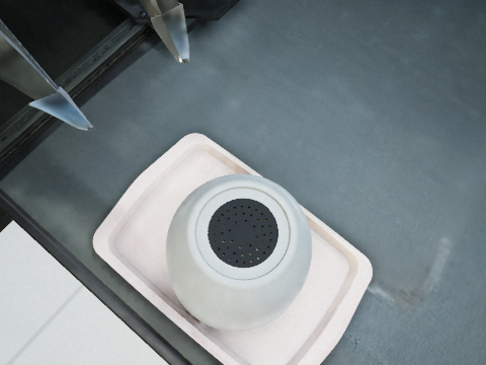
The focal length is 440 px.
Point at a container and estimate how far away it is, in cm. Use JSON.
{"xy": [218, 290], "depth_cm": 28.9}
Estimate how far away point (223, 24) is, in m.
0.487
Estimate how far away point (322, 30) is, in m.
0.491
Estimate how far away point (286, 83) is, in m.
0.466
